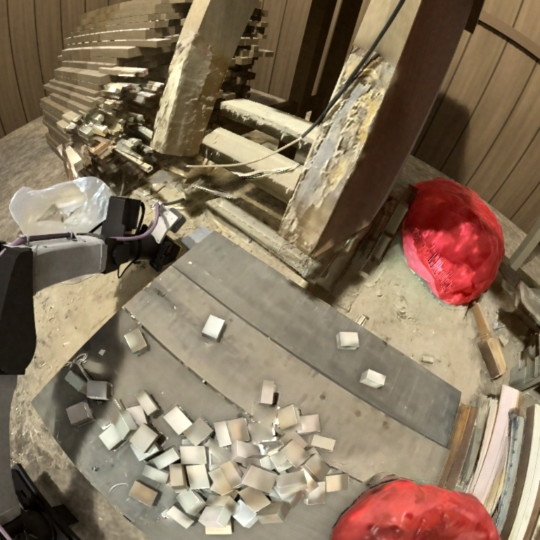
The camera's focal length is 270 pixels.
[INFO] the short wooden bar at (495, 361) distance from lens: 49.2 cm
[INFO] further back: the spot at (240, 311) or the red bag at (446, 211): The red bag at (446, 211)
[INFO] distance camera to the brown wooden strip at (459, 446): 34.1 cm
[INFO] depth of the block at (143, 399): 32.3 cm
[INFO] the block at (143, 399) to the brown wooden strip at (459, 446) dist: 56.0 cm
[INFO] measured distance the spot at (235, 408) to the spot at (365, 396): 21.9 cm
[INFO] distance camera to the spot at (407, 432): 37.1 cm
